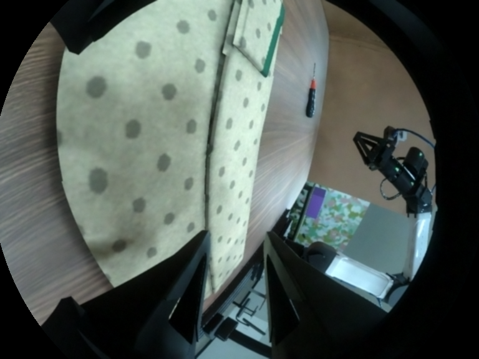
distance left right from fingers to point x=218, y=318?
[A] right: 34 millimeters
[B] left: 34 millimeters

B

Going 160 millimeters along the direction the fingers point: short of point x=244, y=189 still?
[A] Yes
[B] No

B

Which vertical way does the arm shift, in its camera's picture, to aim straight at point x=218, y=318?
[A] up
[B] down

B

Sideways distance, fingertips to point x=192, y=217?
[A] right: 33 millimeters
[B] left: 33 millimeters

B

How far in front of the end effector tip, along its axis, is point x=192, y=217?
[A] 40 millimeters
[B] 12 millimeters
[C] 7 millimeters
[D] 22 millimeters

D

Would the hand remain short of point x=218, y=318 following a 70 millimeters forward move along its axis?
[A] No
[B] Yes

A

What's the sideways correction so the jaws line up with point x=244, y=189?

Right: 5 millimeters.

